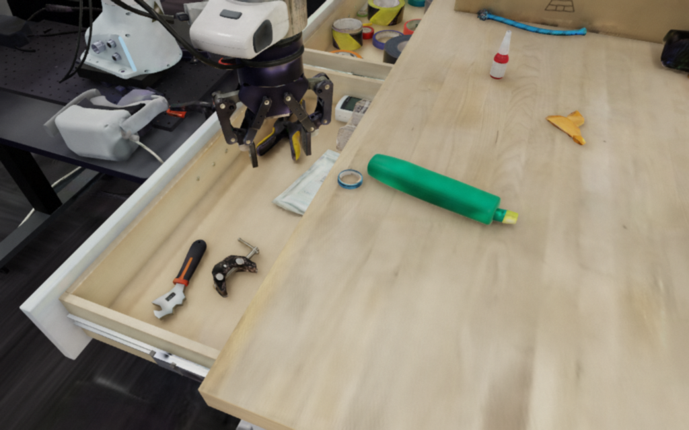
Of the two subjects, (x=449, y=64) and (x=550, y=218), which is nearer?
(x=550, y=218)

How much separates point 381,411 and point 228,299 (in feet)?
1.144

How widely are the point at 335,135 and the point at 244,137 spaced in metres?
0.474

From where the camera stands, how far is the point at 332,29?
4.150 feet

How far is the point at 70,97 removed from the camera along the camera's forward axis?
100.6 centimetres

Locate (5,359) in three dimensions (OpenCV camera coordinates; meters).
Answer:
(-1.047, 0.448, 1.408)

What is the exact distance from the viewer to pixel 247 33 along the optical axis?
406 mm

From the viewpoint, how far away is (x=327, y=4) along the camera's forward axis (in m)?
1.245

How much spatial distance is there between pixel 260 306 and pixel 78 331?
13.07 inches

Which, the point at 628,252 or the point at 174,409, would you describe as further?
the point at 174,409

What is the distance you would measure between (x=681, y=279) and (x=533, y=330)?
8.41 inches

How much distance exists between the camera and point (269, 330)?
50.7cm

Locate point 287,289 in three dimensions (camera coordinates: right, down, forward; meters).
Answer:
(-0.068, 0.090, 0.544)

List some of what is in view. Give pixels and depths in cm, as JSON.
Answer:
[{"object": "blue cord", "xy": [480, 15], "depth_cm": 106.0}, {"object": "green squeeze bottle", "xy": [395, 175], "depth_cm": 64.8}, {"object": "yellow black tape roll", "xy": [348, 37], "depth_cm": 124.8}, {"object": "adjustable wrench", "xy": [172, 296], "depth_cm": 70.2}, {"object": "black clamp", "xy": [224, 265], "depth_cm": 72.8}, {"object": "headset", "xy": [119, 129], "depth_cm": 82.6}]

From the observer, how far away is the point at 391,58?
45.78 inches

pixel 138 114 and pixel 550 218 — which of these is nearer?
pixel 550 218

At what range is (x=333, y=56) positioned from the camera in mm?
1095

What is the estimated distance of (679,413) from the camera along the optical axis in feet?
1.469
